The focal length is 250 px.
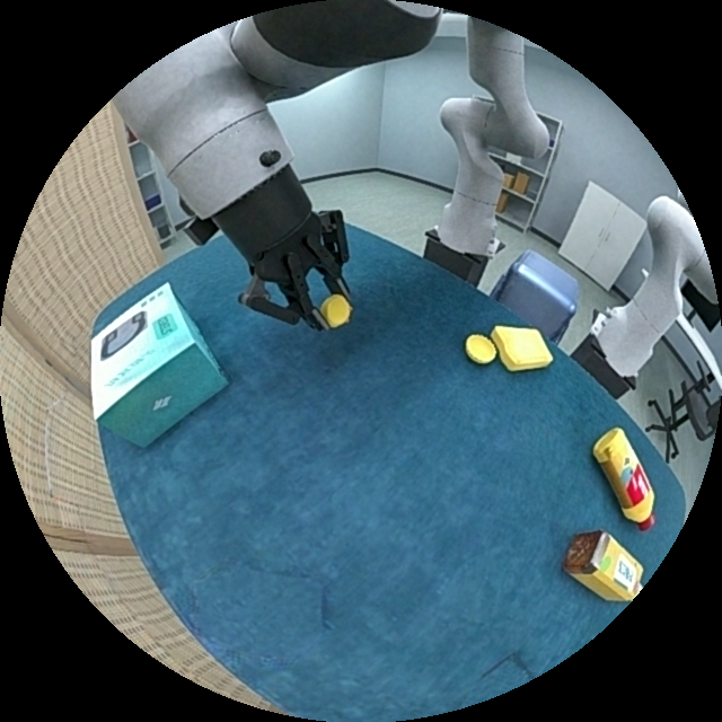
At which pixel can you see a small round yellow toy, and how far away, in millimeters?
(331, 308), 269 millimeters

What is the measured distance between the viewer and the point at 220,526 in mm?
198

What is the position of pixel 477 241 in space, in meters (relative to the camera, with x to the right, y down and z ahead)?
(0.284, -0.290, 0.515)

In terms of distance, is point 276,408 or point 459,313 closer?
point 276,408

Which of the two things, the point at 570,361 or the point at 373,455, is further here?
the point at 570,361

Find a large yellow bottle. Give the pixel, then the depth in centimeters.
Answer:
(622, 455), 19.5 centimeters

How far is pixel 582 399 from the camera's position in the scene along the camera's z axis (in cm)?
31.0

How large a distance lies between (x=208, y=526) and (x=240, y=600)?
91 mm

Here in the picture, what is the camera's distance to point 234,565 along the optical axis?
0.17 meters

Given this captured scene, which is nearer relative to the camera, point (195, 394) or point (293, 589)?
point (293, 589)

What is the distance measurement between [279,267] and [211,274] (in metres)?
0.38

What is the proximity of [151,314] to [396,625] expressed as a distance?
46.5cm

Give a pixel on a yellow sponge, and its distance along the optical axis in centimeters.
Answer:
[521,353], 32.7 centimeters

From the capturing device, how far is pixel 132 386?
185 millimetres

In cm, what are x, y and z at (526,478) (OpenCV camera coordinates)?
(20.8, 14.8, 24.1)

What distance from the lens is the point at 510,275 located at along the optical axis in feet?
1.71

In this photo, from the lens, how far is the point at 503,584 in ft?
0.54

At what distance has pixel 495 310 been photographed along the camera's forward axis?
421mm

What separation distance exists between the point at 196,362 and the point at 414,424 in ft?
0.87

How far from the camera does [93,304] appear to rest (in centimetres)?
41.1
